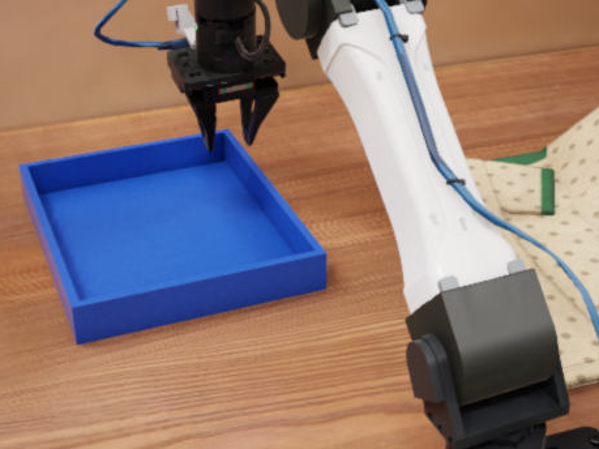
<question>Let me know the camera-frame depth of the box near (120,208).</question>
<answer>About 1120 millimeters.</answer>
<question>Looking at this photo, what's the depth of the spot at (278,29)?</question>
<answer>About 1347 millimeters.</answer>
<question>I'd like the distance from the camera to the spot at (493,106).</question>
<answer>About 1345 millimeters.</answer>
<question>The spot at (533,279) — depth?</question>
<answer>About 670 millimeters.</answer>
